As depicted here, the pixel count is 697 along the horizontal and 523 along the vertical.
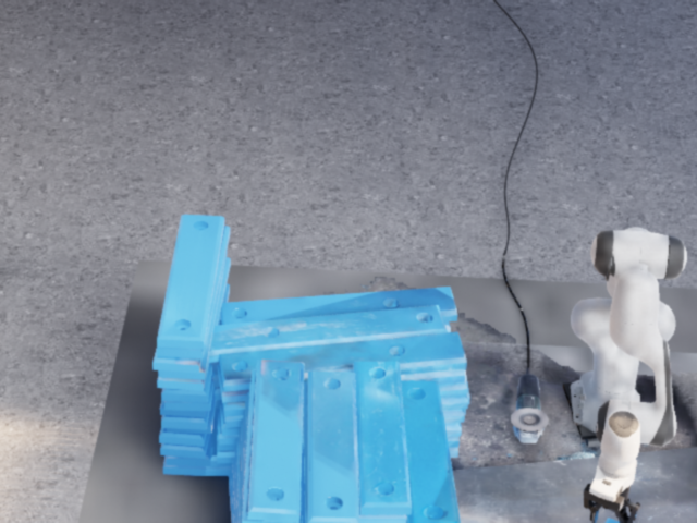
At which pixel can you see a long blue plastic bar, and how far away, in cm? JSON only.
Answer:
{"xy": [389, 327], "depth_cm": 457.9}

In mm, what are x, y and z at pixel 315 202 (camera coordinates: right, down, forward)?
(-100, -178, 5504)

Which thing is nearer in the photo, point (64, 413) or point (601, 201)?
point (64, 413)

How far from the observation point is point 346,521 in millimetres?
3992

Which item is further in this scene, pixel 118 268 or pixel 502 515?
pixel 118 268

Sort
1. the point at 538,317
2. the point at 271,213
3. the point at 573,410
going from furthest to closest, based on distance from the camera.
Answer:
the point at 271,213, the point at 538,317, the point at 573,410

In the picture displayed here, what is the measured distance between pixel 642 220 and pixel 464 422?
1049 mm

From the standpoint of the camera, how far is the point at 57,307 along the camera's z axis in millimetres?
5099

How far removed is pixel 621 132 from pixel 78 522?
7.508 feet

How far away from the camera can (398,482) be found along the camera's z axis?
4113mm

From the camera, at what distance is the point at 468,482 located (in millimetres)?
4573

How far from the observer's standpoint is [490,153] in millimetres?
5721

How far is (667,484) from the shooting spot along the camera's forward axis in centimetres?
458.1

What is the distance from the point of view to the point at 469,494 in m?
4.541

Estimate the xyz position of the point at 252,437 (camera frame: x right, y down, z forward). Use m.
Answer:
(-0.220, 0.401, 4.181)

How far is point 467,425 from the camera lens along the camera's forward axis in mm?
4763

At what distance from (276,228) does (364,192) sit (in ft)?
1.049

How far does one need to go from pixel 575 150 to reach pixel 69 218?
158.5 centimetres
